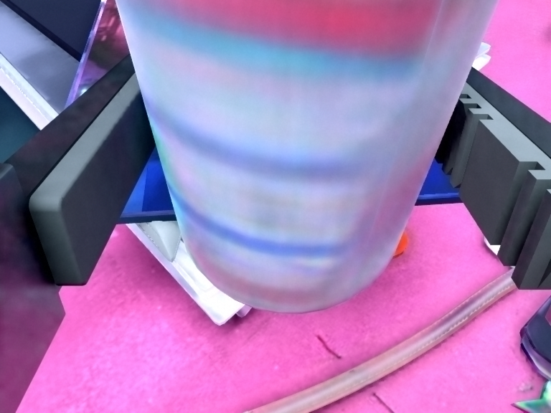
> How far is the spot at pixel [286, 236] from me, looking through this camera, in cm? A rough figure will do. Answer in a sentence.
The spot at pixel [286, 236] lies at roughly 7 cm from the camera.
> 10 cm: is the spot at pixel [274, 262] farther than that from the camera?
No
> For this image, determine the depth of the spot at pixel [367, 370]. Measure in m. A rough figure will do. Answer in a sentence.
Seen from the camera, the spot at pixel [367, 370] lies at a depth of 0.19 m.
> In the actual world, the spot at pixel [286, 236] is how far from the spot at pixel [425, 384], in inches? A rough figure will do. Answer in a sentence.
Measured in 3D, the distance from the spot at pixel [286, 236] to the spot at pixel [425, 384] is 6 in.
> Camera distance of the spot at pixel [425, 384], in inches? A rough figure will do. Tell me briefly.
The spot at pixel [425, 384] sits 8 in from the camera.
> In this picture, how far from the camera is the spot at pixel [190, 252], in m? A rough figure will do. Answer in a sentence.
Along the camera's viewing axis, the spot at pixel [190, 252] is 0.09 m out.
